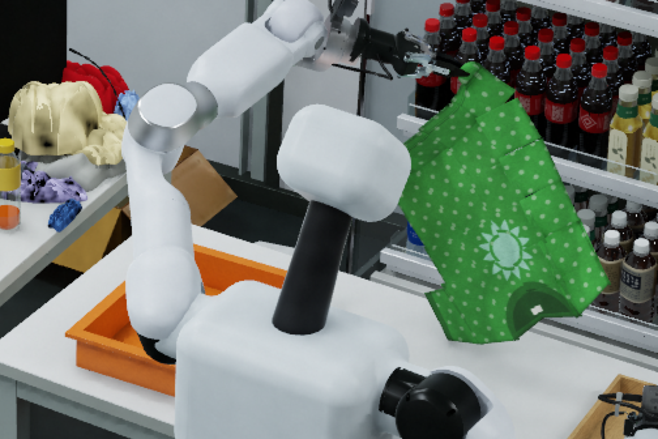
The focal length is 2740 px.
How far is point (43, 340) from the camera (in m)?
4.674
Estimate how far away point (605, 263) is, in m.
5.376
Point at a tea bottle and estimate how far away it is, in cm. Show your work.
Location: (4, 214)
Edge pixels: (5, 138), (5, 231)
Size in the image = 231 − 138 = 93 px
Actual size ≈ 17.4 cm
Distance from the camera = focal length × actual size / size in the image = 2740 × 17.4 / 93 = 512.6 cm
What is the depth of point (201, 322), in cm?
378.3
